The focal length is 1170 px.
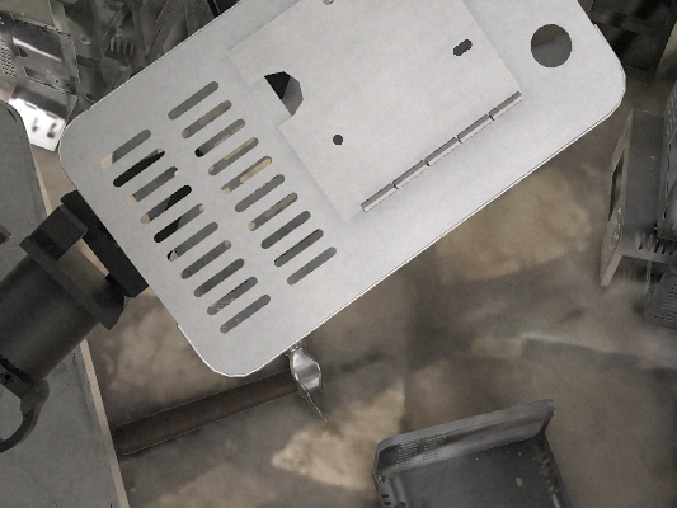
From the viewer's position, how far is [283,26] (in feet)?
1.365

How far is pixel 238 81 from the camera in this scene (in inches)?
16.42

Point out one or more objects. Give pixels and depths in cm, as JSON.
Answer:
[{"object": "hammer", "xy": [235, 403], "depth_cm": 124.1}, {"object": "grey metal chassis", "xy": [402, 163], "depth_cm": 42.5}]

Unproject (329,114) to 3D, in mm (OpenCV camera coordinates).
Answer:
(-3, -50, 421)

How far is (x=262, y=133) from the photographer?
1.376 ft

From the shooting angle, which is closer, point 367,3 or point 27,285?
point 367,3

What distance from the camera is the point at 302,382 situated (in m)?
1.248

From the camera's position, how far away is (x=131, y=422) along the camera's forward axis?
123.1cm

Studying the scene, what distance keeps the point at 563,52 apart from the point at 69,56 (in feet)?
3.227

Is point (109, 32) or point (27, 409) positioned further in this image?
point (109, 32)

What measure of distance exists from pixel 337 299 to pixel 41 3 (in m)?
0.945

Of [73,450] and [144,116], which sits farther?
[73,450]

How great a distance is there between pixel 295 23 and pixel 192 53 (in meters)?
0.038

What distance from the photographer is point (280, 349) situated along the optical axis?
1.399ft

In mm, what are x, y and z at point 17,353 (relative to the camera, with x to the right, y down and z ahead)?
(-175, 54, 637)

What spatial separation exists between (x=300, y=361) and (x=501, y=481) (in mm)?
247

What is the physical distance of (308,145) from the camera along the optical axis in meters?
0.420

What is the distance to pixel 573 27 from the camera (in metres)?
0.430
